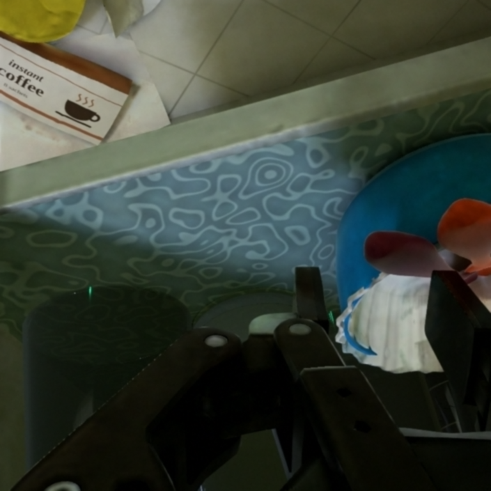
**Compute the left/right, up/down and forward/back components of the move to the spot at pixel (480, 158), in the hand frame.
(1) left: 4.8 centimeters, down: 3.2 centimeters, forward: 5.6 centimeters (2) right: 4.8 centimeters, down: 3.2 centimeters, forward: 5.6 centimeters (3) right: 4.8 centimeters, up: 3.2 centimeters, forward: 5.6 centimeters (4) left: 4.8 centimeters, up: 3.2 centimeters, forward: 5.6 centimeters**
3

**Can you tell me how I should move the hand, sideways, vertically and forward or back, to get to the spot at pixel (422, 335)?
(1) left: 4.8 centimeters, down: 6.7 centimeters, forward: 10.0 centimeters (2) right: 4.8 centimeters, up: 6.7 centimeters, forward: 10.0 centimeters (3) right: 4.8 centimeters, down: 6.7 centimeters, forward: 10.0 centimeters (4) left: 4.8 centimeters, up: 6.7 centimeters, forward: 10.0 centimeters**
3

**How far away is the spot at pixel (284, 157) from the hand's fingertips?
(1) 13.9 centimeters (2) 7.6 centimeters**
2

